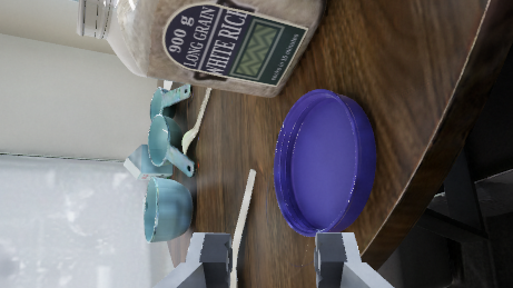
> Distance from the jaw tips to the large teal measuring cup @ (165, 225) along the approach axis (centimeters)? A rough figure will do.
25 cm
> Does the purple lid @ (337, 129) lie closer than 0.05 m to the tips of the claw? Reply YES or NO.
NO
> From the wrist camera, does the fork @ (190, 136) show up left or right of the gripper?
left
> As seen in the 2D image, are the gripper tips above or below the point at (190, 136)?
below
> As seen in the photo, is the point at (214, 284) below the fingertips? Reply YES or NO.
YES
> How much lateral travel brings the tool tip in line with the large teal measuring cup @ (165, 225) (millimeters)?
142 mm left
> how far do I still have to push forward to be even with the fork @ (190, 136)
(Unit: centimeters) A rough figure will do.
35 cm
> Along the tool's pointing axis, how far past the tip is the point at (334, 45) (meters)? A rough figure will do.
0.15 m
